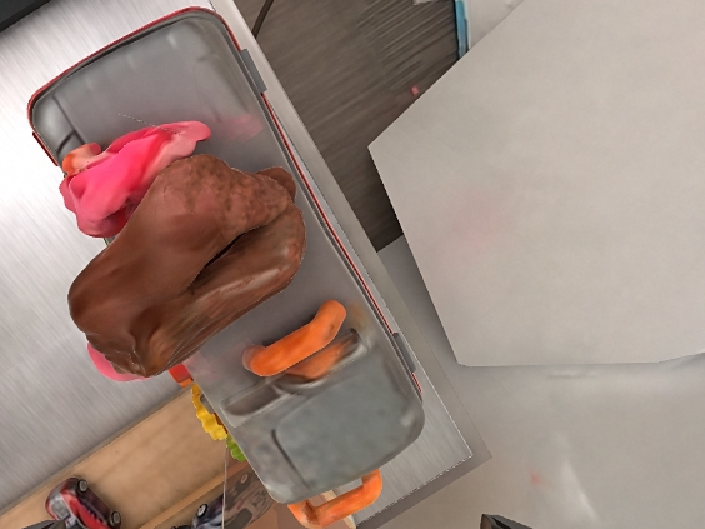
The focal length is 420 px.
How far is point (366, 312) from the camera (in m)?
0.222
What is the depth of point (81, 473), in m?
0.345
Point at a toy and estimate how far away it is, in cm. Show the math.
Pixel: (184, 270)
Endpoints: (81, 271), (302, 210)
Size in the image = sqrt((302 - 81)^2 + (271 - 210)^2) = 229 px
Actual size ≈ 8.3 cm
Depth = focal length * actual size / size in the image = 420 * 8.3 / 229 = 15.2 cm
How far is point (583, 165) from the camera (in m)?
0.666
